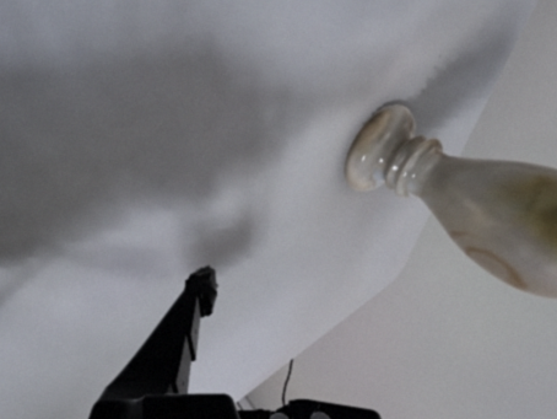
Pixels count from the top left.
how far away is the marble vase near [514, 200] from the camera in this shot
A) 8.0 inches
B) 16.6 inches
A
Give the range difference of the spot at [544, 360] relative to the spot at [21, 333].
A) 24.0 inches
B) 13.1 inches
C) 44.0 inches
A
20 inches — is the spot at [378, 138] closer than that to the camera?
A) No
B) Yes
B
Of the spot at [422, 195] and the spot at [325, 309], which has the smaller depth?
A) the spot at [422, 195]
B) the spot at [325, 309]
A
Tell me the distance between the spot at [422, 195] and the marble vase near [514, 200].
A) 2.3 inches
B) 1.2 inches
A
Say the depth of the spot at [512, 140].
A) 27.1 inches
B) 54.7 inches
A
